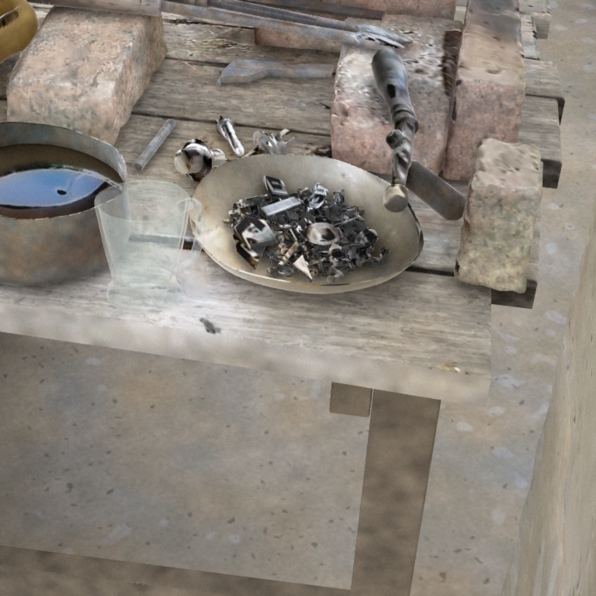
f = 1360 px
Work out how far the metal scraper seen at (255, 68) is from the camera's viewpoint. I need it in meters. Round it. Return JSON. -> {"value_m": 1.4}
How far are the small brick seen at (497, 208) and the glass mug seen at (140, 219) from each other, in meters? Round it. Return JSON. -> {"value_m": 0.3}
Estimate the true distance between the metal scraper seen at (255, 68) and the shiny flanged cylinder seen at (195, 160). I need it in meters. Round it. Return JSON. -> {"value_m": 0.2}
